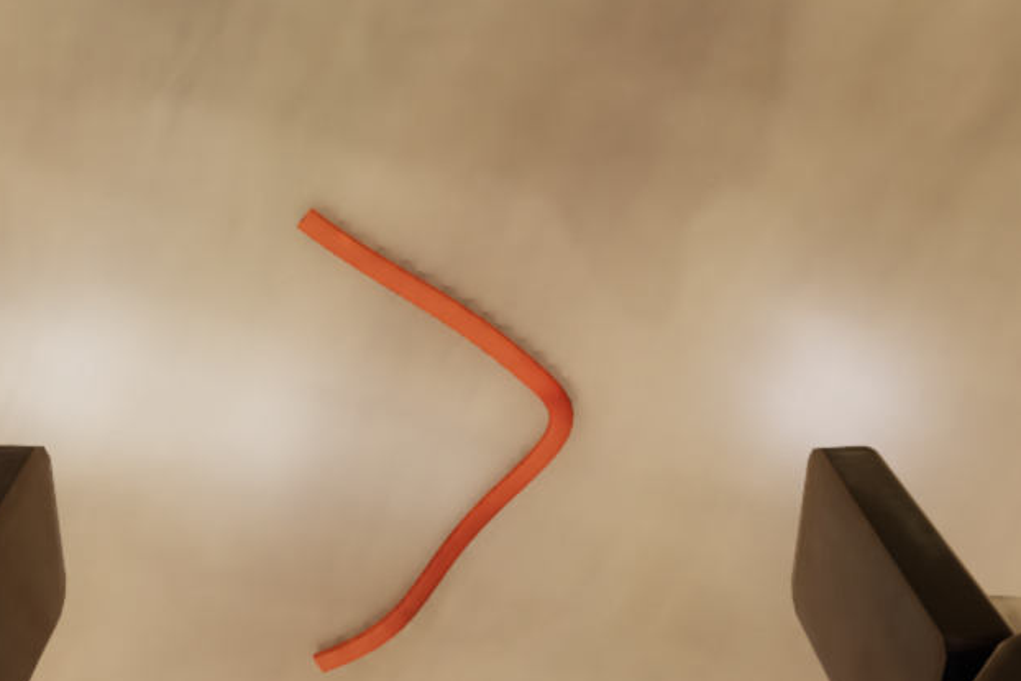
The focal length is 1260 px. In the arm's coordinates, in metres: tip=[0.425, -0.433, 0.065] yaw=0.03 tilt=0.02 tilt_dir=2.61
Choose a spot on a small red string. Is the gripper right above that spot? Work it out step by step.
Small red string: at (343, 250)
Going straight down, the gripper lands at: (424, 369)
Error right in the picture ~ -0.011 m
Error up in the picture ~ 0.019 m
Picture right, in the arm's axes = (cos(yaw), sin(yaw)) = (cos(0.03), sin(0.03)) = (1.000, 0.030)
Picture up, in the arm's axes = (-sin(yaw), cos(yaw)) = (-0.030, 1.000)
Move = error right * picture right + error up * picture up = -0.011 * (1.000, 0.030) + 0.019 * (-0.030, 1.000) = (-0.012, 0.019) m
Goal = tip + move = (0.425, -0.433) + (-0.012, 0.019) = (0.413, -0.414) m
Distance to move = sqrt((-0.012)**2 + 0.019**2) = 0.022 m
Lined up (within 0.02 m)? 0.022 >= 0.02, so no
